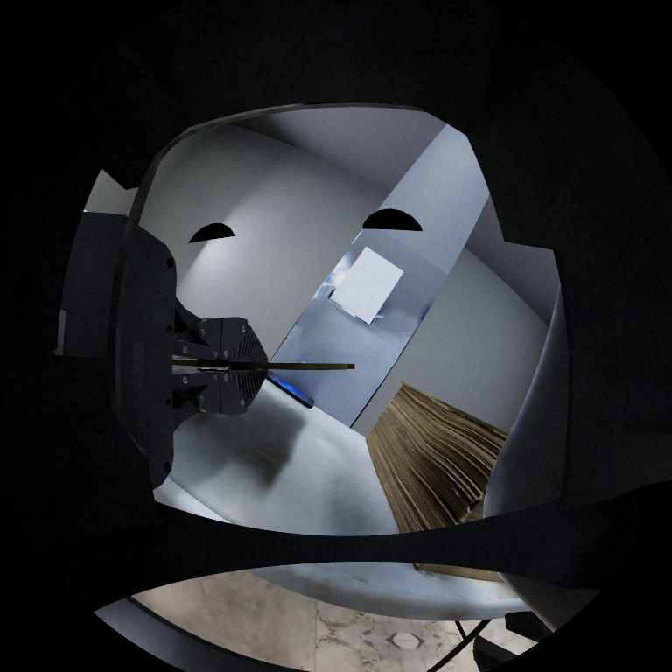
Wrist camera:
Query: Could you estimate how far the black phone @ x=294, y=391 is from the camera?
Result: ~0.719 meters.
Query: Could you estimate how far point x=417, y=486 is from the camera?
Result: ~0.349 meters.
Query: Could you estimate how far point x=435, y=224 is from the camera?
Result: ~0.801 meters.
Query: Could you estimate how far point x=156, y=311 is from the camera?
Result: ~0.065 meters.
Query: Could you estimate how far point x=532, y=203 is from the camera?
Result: ~0.016 meters.
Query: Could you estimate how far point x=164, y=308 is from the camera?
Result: ~0.069 meters.
